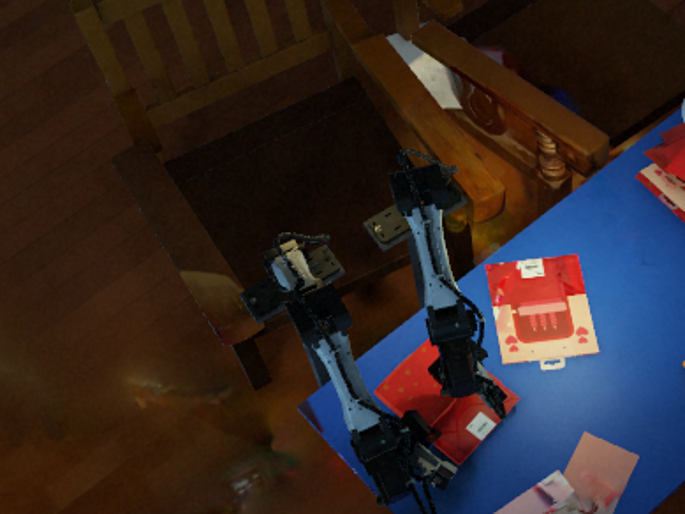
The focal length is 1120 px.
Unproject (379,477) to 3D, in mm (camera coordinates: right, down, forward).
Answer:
(65, 391, 1988)

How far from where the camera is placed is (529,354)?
223.7cm

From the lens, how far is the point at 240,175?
290.6 centimetres

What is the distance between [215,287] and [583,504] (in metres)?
0.863

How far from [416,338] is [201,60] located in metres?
0.957

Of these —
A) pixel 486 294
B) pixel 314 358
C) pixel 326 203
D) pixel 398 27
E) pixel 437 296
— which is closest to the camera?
pixel 437 296

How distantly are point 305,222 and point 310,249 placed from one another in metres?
0.081

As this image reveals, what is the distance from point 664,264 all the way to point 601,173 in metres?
0.265

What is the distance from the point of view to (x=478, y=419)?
2.168m

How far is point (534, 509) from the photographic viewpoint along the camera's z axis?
6.794ft

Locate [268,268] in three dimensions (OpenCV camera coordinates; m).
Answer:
(-0.144, 0.022, 2.189)

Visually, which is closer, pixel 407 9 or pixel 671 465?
pixel 671 465

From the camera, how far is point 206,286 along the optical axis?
7.761 feet

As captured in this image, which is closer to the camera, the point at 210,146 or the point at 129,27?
the point at 129,27

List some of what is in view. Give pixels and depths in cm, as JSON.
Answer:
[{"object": "armchair", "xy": [592, 78], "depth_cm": 290.1}, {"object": "cream-and-red gift bag", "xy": [537, 331], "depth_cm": 226.2}]

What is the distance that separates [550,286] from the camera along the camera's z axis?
2314 mm

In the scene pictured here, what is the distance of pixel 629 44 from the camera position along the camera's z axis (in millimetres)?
2942

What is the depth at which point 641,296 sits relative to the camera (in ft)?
7.456
